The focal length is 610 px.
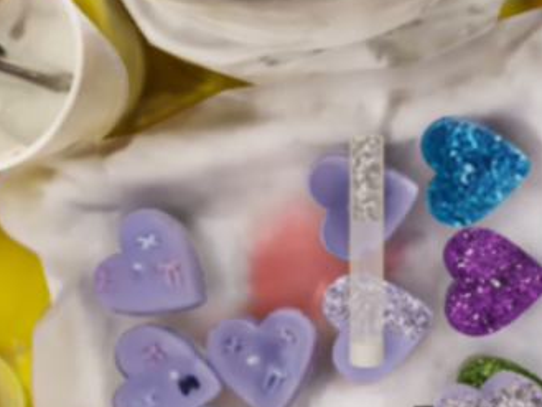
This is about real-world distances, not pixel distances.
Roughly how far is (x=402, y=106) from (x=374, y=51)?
27mm

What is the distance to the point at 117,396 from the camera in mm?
220

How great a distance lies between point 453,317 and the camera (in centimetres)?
20.4

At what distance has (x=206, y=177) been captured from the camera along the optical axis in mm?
214

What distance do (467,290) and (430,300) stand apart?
0.058 ft

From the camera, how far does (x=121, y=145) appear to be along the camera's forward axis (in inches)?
8.21

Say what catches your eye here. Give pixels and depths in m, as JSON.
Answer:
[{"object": "purple glitter heart candle", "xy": [490, 261], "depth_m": 0.202}, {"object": "decorated lilac heart", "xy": [152, 251], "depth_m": 0.217}, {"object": "blue glitter heart candle", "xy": [475, 167], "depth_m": 0.201}, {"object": "white cup", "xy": [37, 84], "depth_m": 0.219}]

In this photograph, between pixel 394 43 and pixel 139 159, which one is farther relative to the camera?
pixel 139 159

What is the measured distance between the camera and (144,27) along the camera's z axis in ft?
0.604

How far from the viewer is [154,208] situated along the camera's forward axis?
0.226 m

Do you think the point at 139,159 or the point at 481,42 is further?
the point at 139,159

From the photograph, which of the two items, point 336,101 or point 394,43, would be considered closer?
point 394,43

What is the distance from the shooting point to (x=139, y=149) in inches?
8.20

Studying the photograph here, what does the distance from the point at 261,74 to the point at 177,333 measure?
0.305 ft

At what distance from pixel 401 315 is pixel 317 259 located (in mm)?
37

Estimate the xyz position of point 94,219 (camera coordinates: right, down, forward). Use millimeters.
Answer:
(-61, 6, 224)

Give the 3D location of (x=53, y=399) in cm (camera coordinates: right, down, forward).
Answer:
(-7.1, 6.5, 21.5)

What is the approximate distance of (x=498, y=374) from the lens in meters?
0.192
